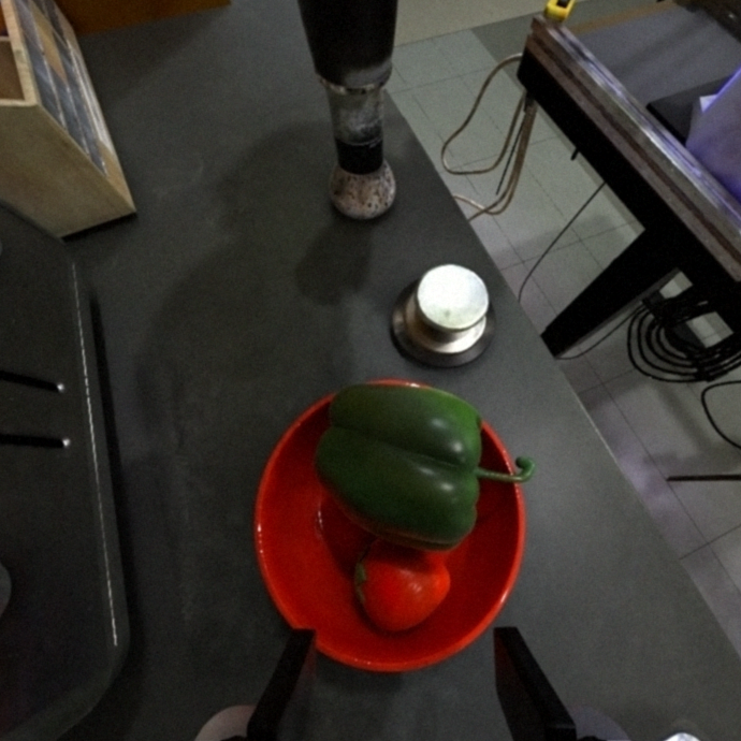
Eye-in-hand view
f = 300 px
By how much should the gripper move forward to bring its tips level with the green bell pepper located at (389, 477)? Answer: roughly 11 millimeters
How far to the side of the end effector does point (14, 555) lie? Answer: left: 164 millimeters
how much do we shift the wrist sideways to center the fingers on the green bell pepper located at (389, 477) Answer: left: 5 millimeters
What's the along-axis gap between the gripper tips and the red fruit located at (390, 579)? Answer: roughly 38 millimeters
Which way is the pepper grinder located at (357, 128) from the fingertips, left or right, and how far? Answer: left: 29 millimeters
